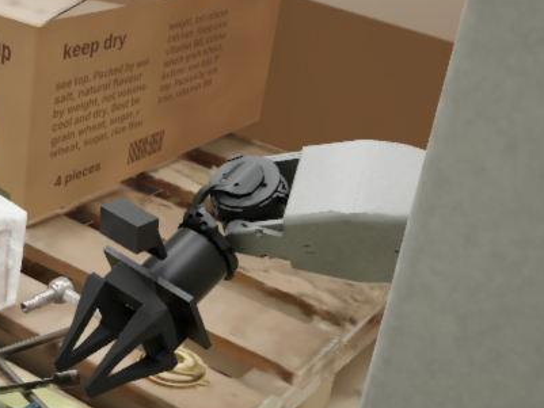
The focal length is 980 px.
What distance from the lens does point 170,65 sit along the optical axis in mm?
1455

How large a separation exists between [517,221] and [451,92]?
4.1cm

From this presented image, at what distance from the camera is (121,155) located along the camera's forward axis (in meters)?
1.427

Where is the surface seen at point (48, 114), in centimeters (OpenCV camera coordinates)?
(-28.6, -11.4, 124.4)

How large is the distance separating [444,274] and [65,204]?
1.102m

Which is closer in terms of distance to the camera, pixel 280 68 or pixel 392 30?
pixel 392 30

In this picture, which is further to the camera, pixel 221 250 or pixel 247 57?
pixel 247 57

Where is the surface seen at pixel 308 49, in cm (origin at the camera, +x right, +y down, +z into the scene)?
(6.1, -25.7, 164.3)

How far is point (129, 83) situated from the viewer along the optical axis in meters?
1.377

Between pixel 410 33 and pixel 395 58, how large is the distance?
0.158 feet

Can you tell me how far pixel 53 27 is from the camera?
46.95 inches

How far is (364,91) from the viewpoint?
1.613 metres

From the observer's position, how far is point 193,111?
5.143ft

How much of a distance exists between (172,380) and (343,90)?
0.752 m

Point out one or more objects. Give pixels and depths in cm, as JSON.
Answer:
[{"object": "ratchet wrench", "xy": [61, 289], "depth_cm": 110.9}]

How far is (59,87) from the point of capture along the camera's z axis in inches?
48.96

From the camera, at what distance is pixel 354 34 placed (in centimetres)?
159.3

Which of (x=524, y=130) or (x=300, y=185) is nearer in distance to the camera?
(x=524, y=130)
